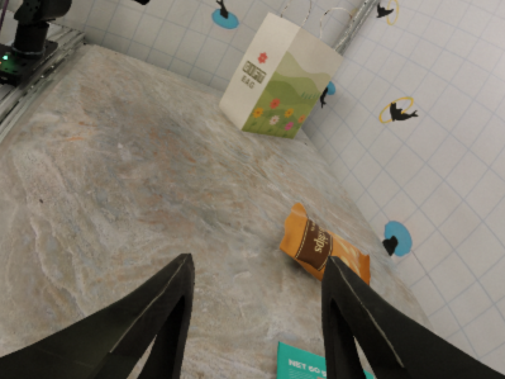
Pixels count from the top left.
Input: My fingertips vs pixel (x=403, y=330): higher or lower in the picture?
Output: higher
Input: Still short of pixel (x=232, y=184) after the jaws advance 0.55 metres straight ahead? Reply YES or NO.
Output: NO
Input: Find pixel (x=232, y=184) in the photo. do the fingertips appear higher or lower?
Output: lower
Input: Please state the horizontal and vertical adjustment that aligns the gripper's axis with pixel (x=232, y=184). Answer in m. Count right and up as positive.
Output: (-0.051, -0.151)
